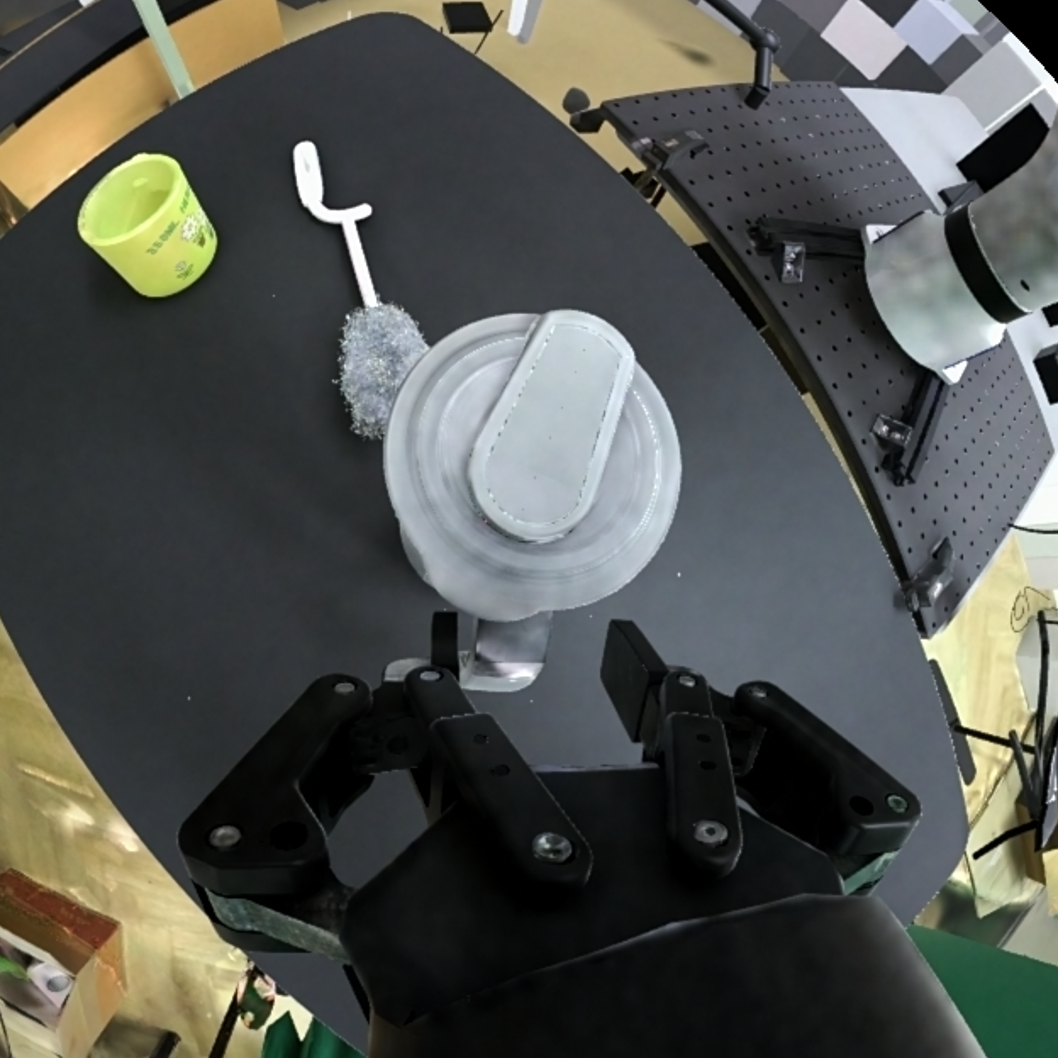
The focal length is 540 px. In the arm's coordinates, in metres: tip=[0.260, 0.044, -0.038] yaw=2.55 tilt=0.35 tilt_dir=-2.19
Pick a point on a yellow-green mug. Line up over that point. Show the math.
Yellow-green mug: at (161, 229)
Going straight down, the gripper lands at: (521, 636)
Offset right in the picture: about -0.234 m
Offset up in the picture: about 0.260 m
Picture right, in the arm's axes = (cos(yaw), sin(yaw)) = (cos(2.55), sin(2.55)) = (-0.830, 0.558)
Picture up, in the arm's axes = (-sin(yaw), cos(yaw)) = (-0.558, -0.830)
Move = offset right * picture right + offset up * picture up = -0.234 * (-0.830, 0.558) + 0.260 * (-0.558, -0.830) = (0.049, -0.346) m
Goal = tip + move = (0.260, 0.044) + (0.049, -0.346) = (0.309, -0.302) m
Length of the move = sqrt(0.049^2 + (-0.346)^2) = 0.349 m
Lined up before moving (within 0.02 m)? 0.349 >= 0.02, so no
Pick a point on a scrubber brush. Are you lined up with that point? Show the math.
Scrubber brush: at (385, 361)
Going straight down, the gripper lands at: (521, 636)
Offset right in the picture: about -0.064 m
Offset up in the picture: about 0.157 m
Picture right, in the arm's axes = (cos(yaw), sin(yaw)) = (cos(2.55), sin(2.55)) = (-0.830, 0.558)
Picture up, in the arm's axes = (-sin(yaw), cos(yaw)) = (-0.558, -0.830)
Move = offset right * picture right + offset up * picture up = -0.064 * (-0.830, 0.558) + 0.157 * (-0.558, -0.830) = (-0.034, -0.166) m
Goal = tip + move = (0.260, 0.044) + (-0.034, -0.166) = (0.226, -0.122) m
Length of the move = sqrt((-0.034)^2 + (-0.166)^2) = 0.169 m
Lined up (within 0.02 m)? 0.169 >= 0.02, so no
